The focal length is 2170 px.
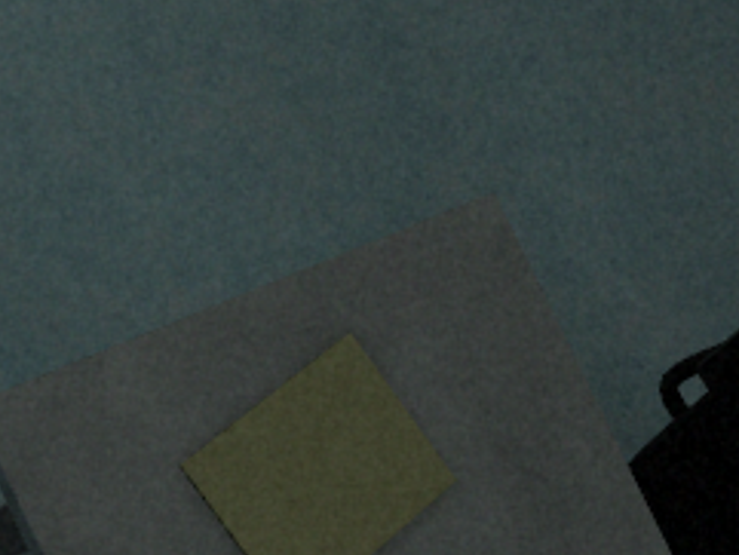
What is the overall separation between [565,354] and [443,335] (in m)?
0.176

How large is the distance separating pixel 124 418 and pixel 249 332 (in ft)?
0.631

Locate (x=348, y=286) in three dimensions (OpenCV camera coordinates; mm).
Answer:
(-25, 11, 2501)

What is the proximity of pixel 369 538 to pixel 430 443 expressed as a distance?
152mm

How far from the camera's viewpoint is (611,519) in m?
2.586

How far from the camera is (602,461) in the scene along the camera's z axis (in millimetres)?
2607

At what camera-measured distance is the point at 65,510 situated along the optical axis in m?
2.232

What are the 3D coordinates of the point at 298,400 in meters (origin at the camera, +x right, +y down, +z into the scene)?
(-0.078, 0.137, 2.410)

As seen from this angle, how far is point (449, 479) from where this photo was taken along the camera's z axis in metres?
2.478

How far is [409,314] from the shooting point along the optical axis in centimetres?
253.2

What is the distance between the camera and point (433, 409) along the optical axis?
2.507m

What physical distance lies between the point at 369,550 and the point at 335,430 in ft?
0.457

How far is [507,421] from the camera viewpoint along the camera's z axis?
8.381 feet

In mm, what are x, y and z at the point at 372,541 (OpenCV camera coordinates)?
(3, 293, 2399)

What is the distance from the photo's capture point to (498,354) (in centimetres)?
257.9

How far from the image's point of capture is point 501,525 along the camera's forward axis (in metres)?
2.502

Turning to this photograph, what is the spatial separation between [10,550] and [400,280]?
0.744 metres

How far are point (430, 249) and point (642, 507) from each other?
0.406 metres
